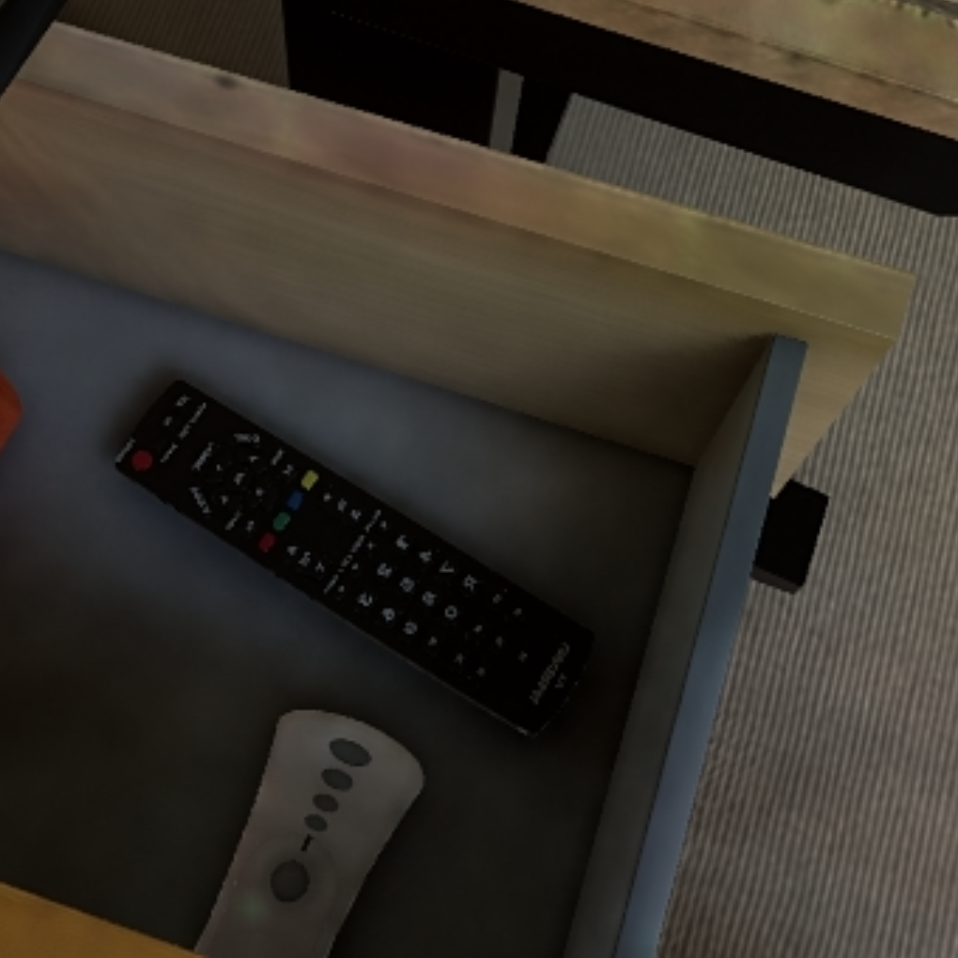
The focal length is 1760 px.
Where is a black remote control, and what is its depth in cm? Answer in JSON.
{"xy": [181, 443], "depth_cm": 73.4}
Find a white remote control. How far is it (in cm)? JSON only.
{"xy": [260, 908], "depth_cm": 64.9}
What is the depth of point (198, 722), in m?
0.71
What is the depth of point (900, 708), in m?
1.22
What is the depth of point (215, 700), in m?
0.71
